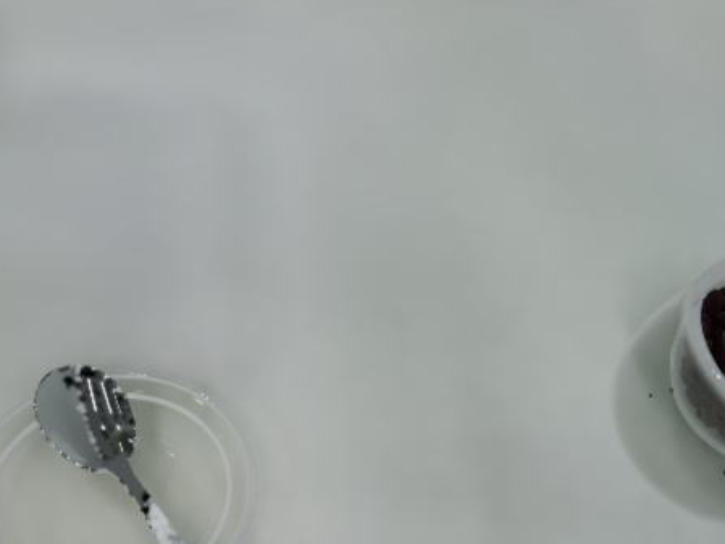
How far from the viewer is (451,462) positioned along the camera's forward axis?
0.350 m

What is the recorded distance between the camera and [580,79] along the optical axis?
52.3 centimetres

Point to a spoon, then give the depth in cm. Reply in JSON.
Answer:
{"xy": [94, 425], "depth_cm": 30.8}

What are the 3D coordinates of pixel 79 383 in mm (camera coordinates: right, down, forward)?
(-92, 38, 310)

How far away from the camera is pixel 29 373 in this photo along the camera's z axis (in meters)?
0.348

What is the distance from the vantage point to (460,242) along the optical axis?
424mm

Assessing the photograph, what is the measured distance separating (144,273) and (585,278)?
0.678ft

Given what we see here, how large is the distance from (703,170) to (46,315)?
362 mm

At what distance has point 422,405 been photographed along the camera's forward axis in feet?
1.194

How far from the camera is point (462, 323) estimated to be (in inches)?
15.50

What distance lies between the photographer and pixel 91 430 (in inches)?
12.09

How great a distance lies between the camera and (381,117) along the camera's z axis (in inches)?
18.44

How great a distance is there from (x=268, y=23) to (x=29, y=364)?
0.238 metres

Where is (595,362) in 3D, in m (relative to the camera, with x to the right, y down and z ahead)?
(0.111, 0.043, 0.392)

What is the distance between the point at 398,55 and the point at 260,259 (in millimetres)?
172

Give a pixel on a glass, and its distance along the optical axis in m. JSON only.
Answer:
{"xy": [690, 396], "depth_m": 0.308}
